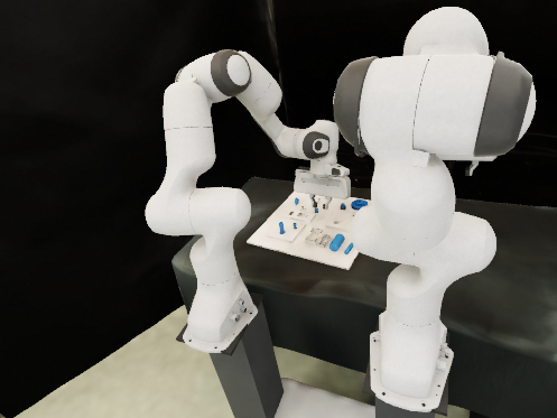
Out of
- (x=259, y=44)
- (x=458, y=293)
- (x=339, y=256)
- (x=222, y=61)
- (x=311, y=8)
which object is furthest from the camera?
(x=259, y=44)

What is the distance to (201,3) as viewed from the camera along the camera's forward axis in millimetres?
1572

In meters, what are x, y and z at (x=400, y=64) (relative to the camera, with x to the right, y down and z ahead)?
(0.136, -0.161, 0.409)

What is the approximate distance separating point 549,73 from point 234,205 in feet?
4.59

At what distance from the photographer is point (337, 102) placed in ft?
1.45

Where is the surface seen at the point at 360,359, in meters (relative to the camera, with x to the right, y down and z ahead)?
(0.251, 0.460, 1.127)

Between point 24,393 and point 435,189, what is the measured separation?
2.04 metres

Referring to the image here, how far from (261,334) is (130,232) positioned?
988mm

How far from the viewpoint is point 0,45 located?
4.197 feet

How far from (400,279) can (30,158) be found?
4.843 feet

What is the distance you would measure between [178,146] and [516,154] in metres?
1.49

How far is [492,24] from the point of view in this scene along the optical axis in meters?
1.43

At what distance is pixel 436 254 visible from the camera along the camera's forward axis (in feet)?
2.09

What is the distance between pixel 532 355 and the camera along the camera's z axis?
819mm

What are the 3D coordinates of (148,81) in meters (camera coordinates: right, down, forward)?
(-0.556, -0.546, 1.582)

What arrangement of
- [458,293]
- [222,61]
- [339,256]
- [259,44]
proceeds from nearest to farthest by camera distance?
[222,61] < [458,293] < [339,256] < [259,44]

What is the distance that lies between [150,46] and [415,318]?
1.43 m

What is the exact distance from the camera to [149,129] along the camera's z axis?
166.7 centimetres

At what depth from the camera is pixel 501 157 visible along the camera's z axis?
164.1 centimetres

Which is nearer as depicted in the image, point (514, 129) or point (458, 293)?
point (514, 129)

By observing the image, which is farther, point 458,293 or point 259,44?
point 259,44

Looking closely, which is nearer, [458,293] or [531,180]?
[458,293]

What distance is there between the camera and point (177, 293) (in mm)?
2067
